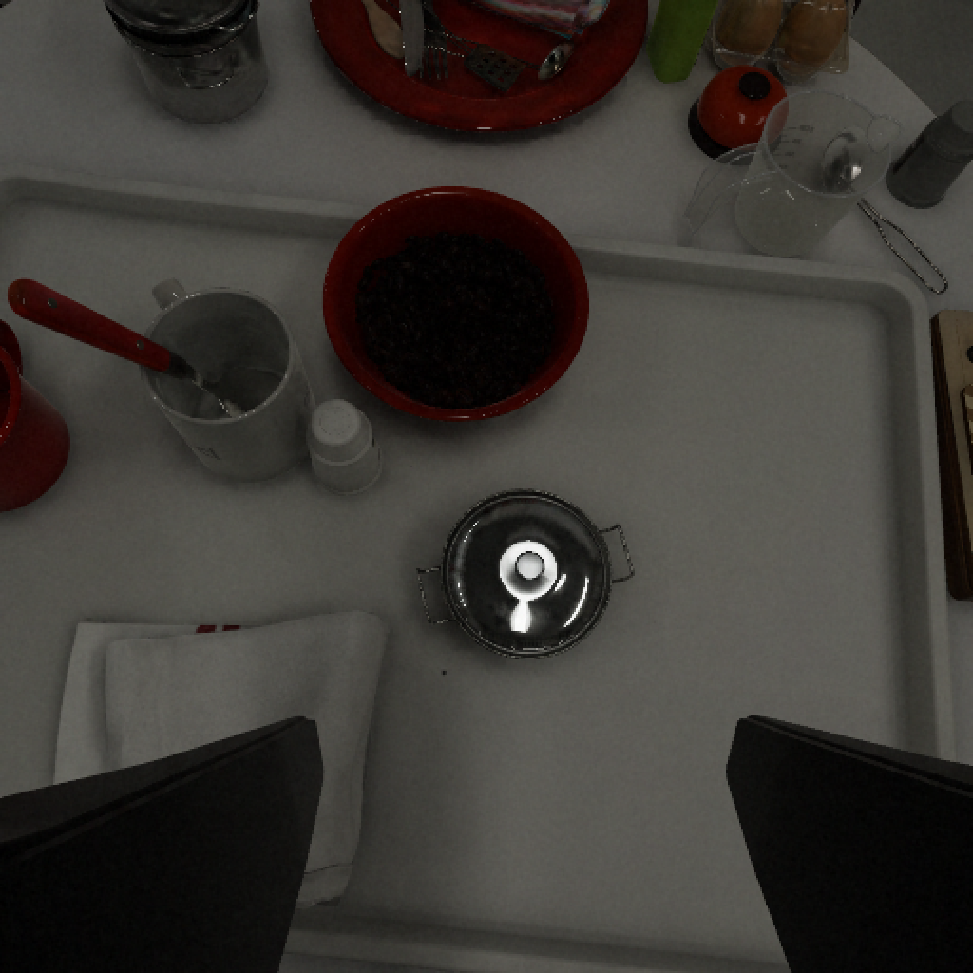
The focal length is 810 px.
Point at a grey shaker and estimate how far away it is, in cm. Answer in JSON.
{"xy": [930, 154], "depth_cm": 56.6}
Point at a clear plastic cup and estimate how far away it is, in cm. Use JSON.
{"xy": [802, 151], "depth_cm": 57.0}
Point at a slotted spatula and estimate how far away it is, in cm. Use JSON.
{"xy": [472, 65], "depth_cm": 61.2}
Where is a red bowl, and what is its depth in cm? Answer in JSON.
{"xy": [381, 236], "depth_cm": 51.7}
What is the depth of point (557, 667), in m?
0.48
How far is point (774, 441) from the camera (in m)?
0.54
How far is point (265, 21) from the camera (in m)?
0.62
